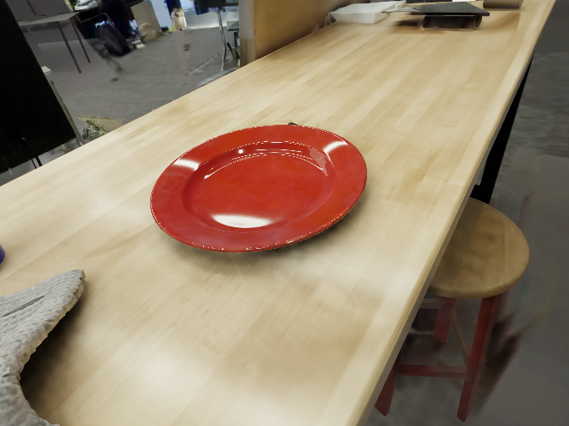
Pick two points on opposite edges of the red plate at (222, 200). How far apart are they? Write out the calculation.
Actual size ≈ 25.0 cm
Edge pixels: (150, 206), (366, 170)
Size in pixels = √((366 − 150)² + (206 − 170)²) = 219 px
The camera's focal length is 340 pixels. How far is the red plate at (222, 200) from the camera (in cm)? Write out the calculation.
Distance = focal length × actual size / size in pixels = 340 × 25.0 / 219 = 38.8 cm
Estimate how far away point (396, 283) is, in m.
0.287
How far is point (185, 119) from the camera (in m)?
0.648
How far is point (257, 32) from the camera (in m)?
0.906
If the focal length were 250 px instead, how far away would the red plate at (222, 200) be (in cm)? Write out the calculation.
Distance = focal length × actual size / size in pixels = 250 × 25.0 / 219 = 28.5 cm
